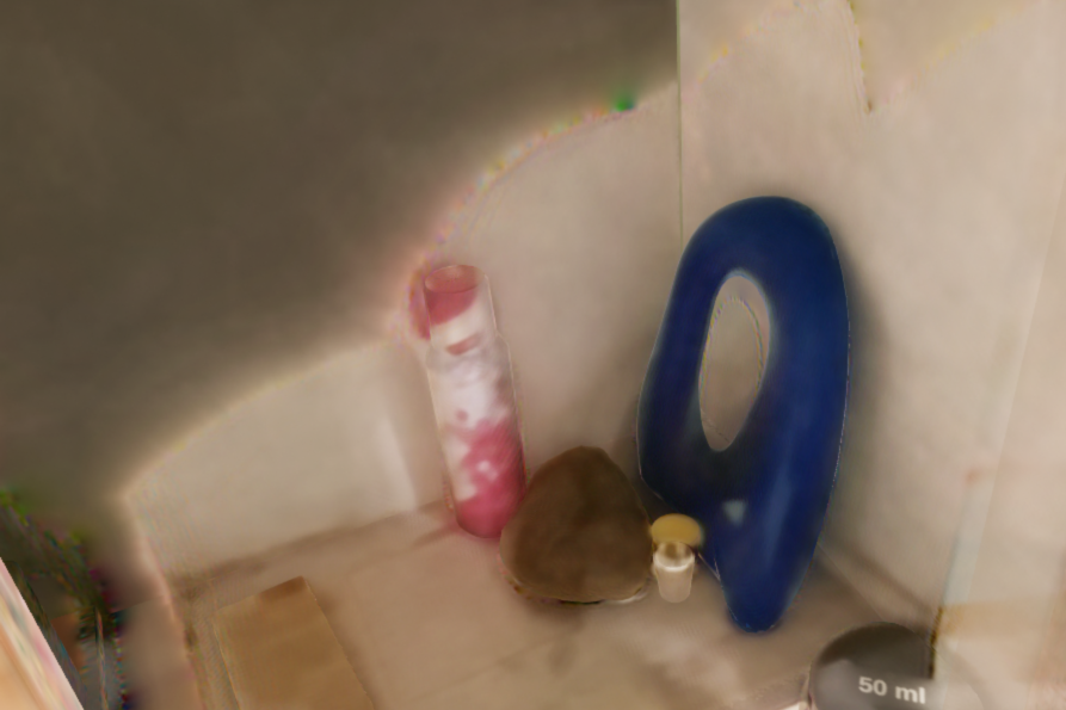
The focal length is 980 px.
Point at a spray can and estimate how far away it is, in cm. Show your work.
Location: (481, 458)
Edge pixels: (440, 441), (520, 426)
Apparent size = √((520 − 440)² + (441 − 426)²) = 81 px
Real size ≈ 4.3 cm
Depth = focal length × real size ÷ apparent size = 980 × 4.3 ÷ 81 = 52.0 cm
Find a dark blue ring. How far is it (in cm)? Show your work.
Location: (746, 524)
Edge pixels: (715, 576), (775, 195)
Apparent size = √((775 − 715)² + (576 − 195)²) = 386 px
Real size ≈ 19.8 cm
Depth = focal length × real size ÷ apparent size = 980 × 19.8 ÷ 386 = 50.3 cm
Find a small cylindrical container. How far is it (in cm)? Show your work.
Location: (679, 573)
Edge pixels: (673, 540), (673, 602)
Apparent size = 602 − 540 = 62 px
Real size ≈ 3.1 cm
Depth = focal length × real size ÷ apparent size = 980 × 3.1 ÷ 62 = 49.0 cm
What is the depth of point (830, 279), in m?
0.427
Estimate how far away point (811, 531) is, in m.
0.450
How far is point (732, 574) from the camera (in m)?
0.501
